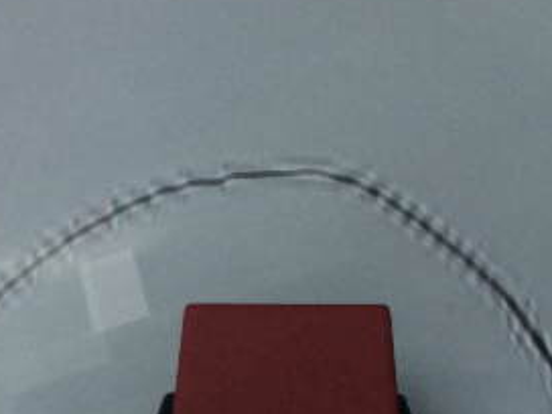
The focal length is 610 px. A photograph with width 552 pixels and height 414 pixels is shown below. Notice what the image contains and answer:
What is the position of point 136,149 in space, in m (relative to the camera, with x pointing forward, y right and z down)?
(0.239, -0.054, -0.023)

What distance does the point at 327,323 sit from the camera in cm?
14.5

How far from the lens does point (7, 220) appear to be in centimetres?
22.4

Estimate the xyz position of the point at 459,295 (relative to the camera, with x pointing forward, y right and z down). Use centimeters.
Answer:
(20.8, 6.3, 3.0)

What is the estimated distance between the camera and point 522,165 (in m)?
0.23

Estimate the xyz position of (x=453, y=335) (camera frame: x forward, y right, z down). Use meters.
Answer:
(0.201, 0.059, 0.042)

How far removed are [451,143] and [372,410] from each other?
0.444ft

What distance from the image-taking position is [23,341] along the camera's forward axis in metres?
0.20

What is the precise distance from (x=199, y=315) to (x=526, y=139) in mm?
160

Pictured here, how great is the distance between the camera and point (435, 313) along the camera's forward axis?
205mm

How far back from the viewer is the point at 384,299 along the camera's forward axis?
0.682ft

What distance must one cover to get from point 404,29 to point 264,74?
0.225 feet

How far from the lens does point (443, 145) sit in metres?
0.24

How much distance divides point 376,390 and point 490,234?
105 millimetres

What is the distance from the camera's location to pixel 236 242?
0.22 metres

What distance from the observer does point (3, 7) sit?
10.94 inches

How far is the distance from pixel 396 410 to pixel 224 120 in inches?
5.68
